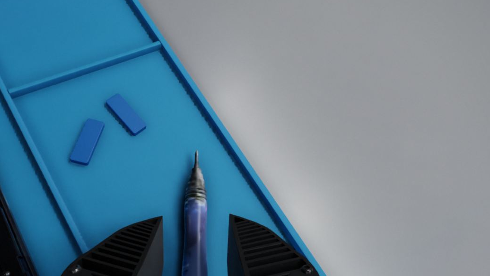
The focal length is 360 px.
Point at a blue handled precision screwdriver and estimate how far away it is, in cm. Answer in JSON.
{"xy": [198, 273], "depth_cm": 16.0}
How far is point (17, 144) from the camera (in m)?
0.180
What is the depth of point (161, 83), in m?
0.212
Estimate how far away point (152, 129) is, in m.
0.199
